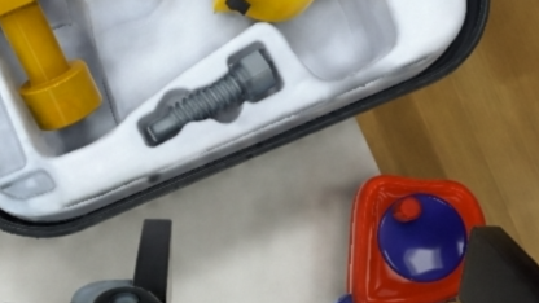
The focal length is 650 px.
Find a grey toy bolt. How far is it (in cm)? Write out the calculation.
Pixel: (198, 106)
Opposite edges: (151, 135), (269, 65)
Span in pixels = sqrt((269 - 151)^2 + (135 - 65)^2) = 137 px
Real span ≈ 5.2 cm
Depth = focal length * real span / span in pixels = 650 * 5.2 / 137 = 24.7 cm
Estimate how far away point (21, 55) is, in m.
0.247
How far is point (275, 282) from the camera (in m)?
0.283
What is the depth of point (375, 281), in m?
0.259
